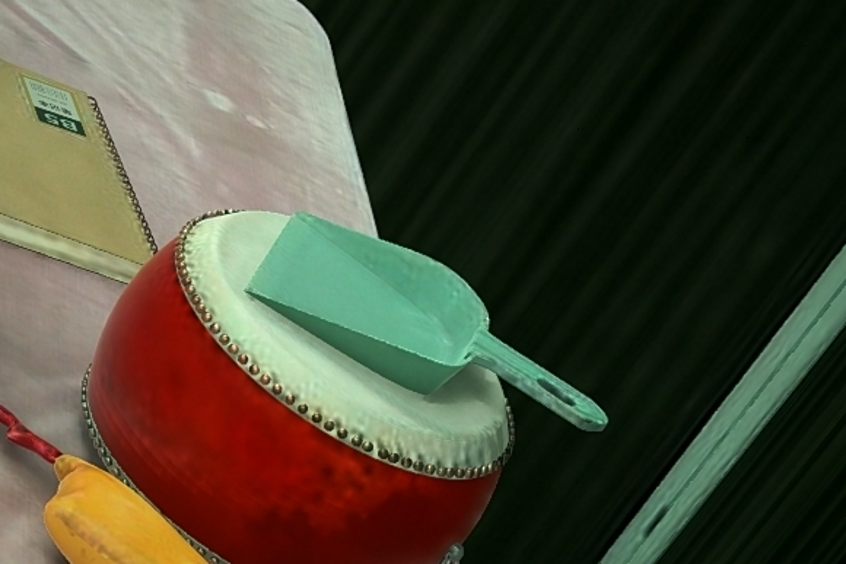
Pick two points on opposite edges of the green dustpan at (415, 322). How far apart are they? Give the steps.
Real size ≈ 20.5 cm
Endpoints: (276, 239), (596, 431)
Size in the image = √((596 − 276)² + (431 − 239)²) = 373 px
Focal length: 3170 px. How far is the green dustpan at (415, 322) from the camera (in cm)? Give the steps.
Distance = focal length × real size ÷ size in the image = 3170 × 20.5 ÷ 373 = 174.2 cm
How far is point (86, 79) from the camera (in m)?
2.11
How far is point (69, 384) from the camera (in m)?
1.76
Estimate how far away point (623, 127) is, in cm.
271.7
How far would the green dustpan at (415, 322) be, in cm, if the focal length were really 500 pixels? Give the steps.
Distance = focal length × real size ÷ size in the image = 500 × 20.5 ÷ 373 = 27.5 cm
